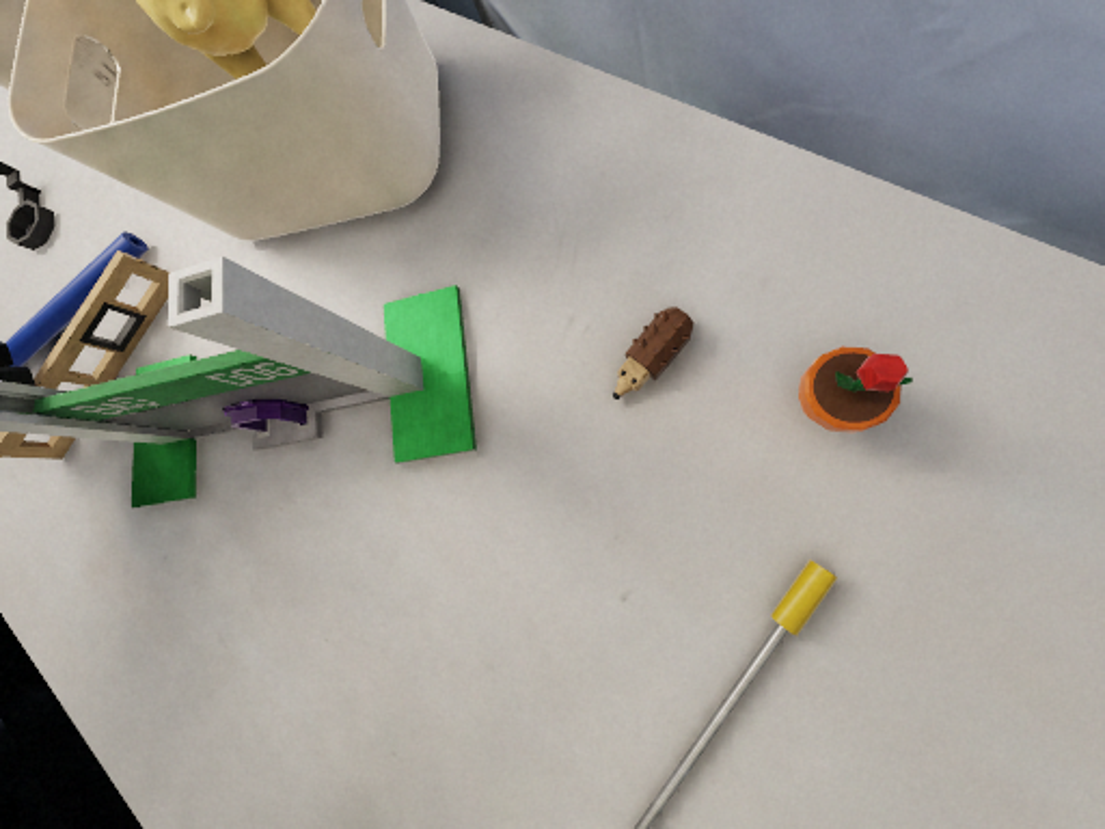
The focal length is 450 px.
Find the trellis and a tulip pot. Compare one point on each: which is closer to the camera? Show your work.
Trellis: at (121, 268), depth ≈ 39.5 cm
Tulip pot: at (836, 389), depth ≈ 24.1 cm
Comparison: 24.1 < 39.5
Closer: tulip pot
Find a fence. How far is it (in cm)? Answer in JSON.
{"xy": [428, 411], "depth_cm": 34.0}
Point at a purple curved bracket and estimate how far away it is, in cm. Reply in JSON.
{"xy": [249, 413], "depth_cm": 33.6}
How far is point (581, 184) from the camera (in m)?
0.345
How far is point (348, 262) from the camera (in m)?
0.390
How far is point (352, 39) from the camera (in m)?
0.257
